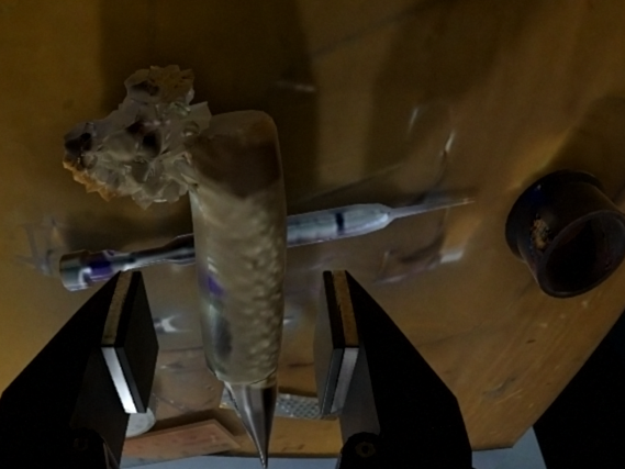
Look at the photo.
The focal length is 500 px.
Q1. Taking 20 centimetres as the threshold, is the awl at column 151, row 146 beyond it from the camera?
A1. No.

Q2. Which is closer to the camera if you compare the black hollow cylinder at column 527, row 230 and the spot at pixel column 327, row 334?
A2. The spot at pixel column 327, row 334.

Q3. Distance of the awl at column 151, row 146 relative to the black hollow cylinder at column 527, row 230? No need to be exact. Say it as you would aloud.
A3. Ten centimetres.

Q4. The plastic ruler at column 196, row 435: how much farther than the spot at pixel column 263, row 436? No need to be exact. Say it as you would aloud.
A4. Five centimetres.

